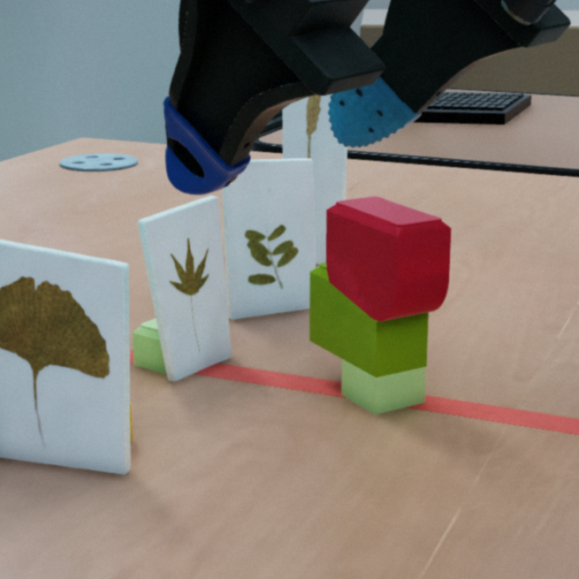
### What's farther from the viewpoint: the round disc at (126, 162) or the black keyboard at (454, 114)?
black keyboard

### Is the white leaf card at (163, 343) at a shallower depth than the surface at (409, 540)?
no

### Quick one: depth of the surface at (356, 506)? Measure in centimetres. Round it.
52

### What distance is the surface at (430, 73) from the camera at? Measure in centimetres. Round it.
43

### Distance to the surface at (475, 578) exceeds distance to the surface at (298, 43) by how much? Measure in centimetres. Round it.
16

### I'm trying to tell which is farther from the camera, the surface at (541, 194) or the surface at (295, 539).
surface at (541, 194)

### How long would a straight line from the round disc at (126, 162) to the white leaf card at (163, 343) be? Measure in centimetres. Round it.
60

